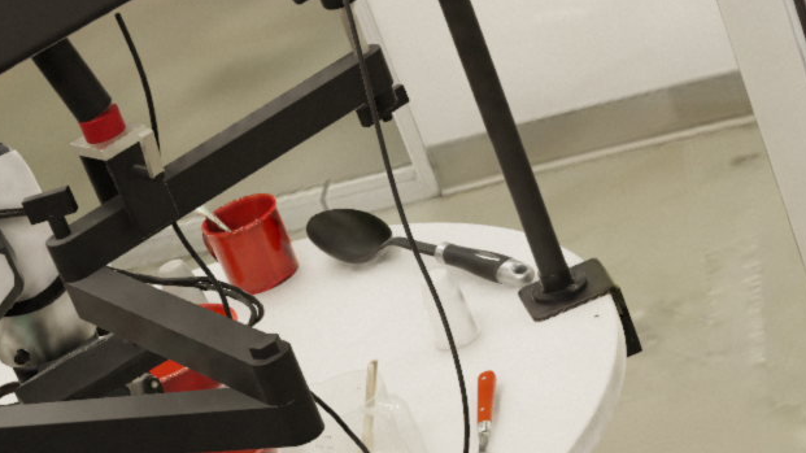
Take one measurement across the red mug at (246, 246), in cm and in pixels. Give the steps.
Real size ≈ 8.3 cm
Edges: (214, 259), (286, 231)
Apparent size = √((286 - 214)² + (259 - 231)²) = 77 px
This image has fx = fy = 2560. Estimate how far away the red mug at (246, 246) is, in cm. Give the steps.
Distance from the camera = focal length · real size / apparent size = 2560 · 8.3 / 77 = 275.9 cm
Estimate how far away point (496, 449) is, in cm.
224.8
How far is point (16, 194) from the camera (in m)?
2.013
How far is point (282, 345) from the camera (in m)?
1.298
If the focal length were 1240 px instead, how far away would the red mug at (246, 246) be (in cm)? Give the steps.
Distance from the camera = focal length · real size / apparent size = 1240 · 8.3 / 77 = 133.7 cm
